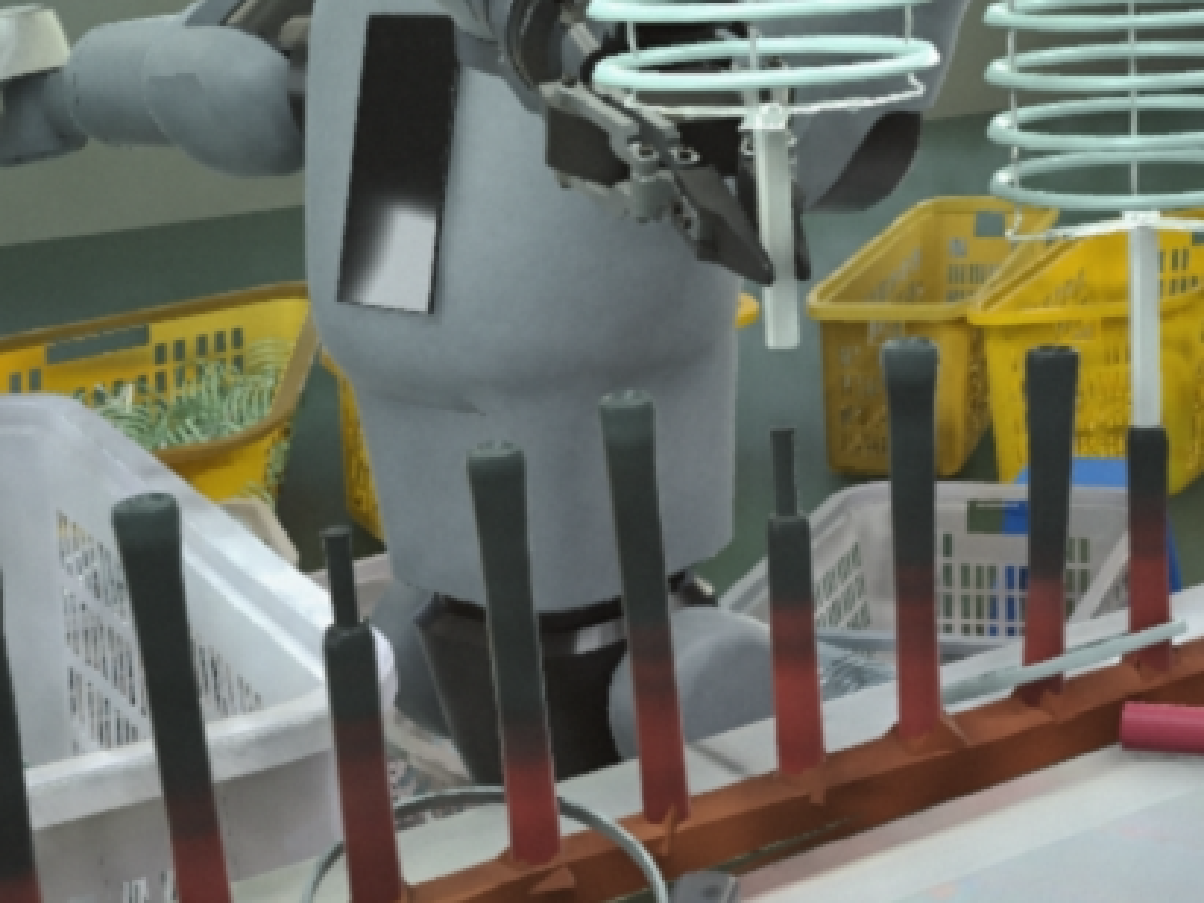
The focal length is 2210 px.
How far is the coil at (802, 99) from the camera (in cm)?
72.7
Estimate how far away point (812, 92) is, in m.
1.080
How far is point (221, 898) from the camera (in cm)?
64.5
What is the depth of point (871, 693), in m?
0.910
